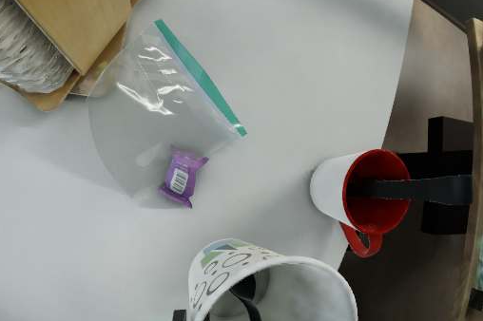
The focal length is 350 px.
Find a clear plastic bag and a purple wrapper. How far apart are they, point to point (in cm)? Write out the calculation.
Clear plastic bag: pixel (129, 96), depth ≈ 36.5 cm
Purple wrapper: pixel (182, 188), depth ≈ 40.3 cm
Difference across the image ≈ 11.4 cm
Depth difference = 40.3 - 36.5 = 3.8 cm
Total distance = √(difference across the image² + depth difference²) = √(11.4² + 3.8²) = 12.0 cm
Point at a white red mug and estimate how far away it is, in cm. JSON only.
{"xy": [382, 161], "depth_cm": 35.4}
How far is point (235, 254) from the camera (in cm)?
19.1
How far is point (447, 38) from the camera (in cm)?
141.0
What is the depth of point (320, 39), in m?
0.436
